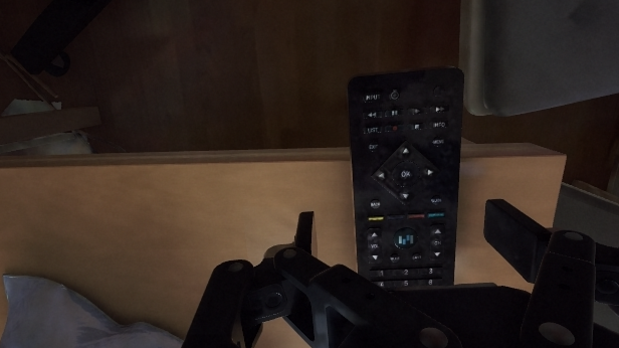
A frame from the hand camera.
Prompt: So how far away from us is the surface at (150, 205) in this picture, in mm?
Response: The camera is 206 millimeters from the surface at (150, 205).

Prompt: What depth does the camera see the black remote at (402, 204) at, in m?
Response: Maybe 0.166 meters.

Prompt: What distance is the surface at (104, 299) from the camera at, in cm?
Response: 23.1 centimeters or so.

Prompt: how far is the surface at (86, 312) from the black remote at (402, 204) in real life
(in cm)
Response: They're about 23.1 centimeters apart.

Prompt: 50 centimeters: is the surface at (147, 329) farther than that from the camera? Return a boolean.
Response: false

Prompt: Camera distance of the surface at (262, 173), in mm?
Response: Around 195 millimeters.

